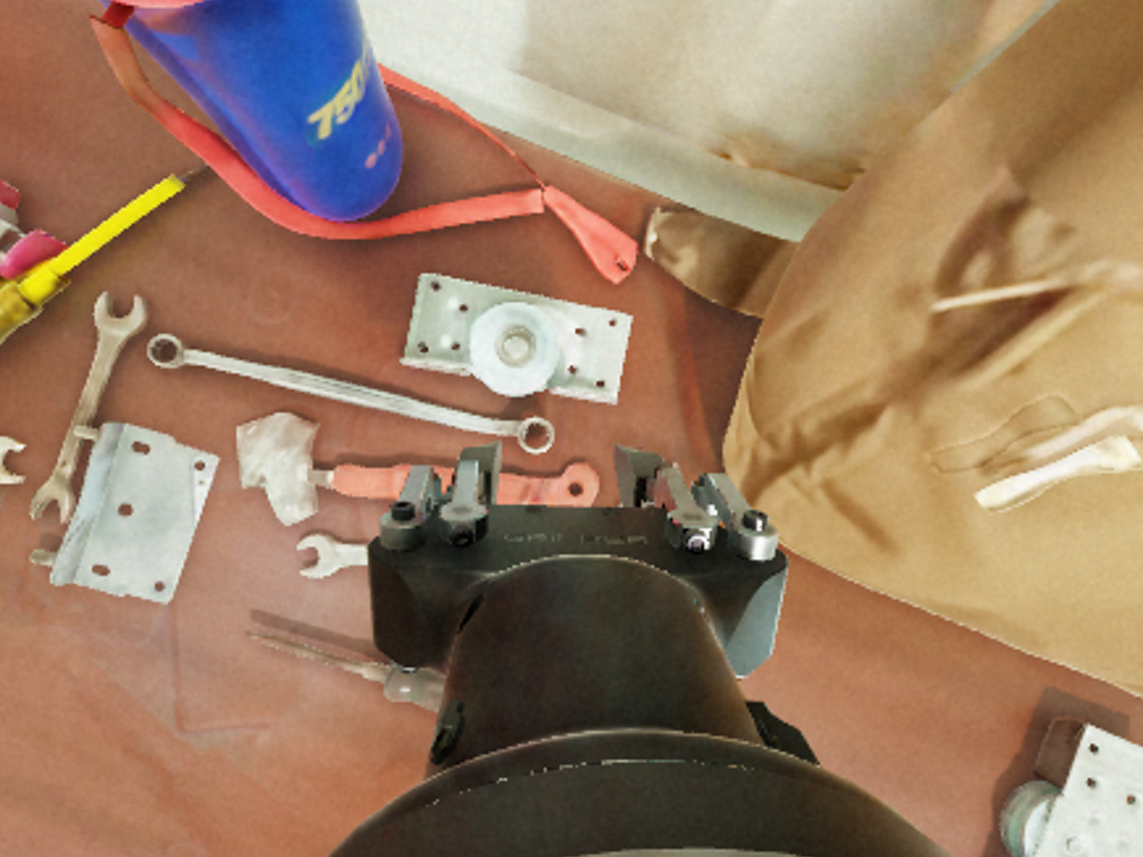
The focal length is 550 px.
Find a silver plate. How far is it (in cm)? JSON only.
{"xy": [526, 350], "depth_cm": 27.5}
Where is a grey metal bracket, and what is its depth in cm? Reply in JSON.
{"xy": [122, 479], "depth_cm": 28.3}
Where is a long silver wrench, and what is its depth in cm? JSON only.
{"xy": [327, 387], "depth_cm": 27.7}
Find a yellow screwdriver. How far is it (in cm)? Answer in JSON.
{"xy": [27, 298], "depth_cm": 27.7}
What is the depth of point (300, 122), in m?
0.201
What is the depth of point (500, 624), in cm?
8.2
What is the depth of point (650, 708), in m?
0.060
